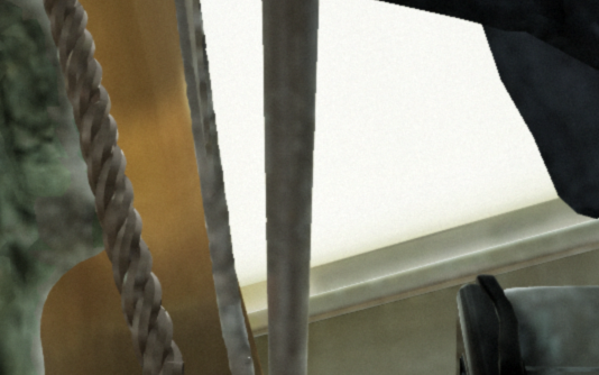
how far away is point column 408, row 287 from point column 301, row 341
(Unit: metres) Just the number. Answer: 0.997
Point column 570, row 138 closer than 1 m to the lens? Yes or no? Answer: Yes.
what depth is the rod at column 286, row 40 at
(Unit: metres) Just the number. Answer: 0.134
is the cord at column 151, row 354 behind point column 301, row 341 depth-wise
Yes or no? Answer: Yes.
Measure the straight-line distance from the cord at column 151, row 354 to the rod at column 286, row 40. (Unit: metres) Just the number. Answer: 0.183
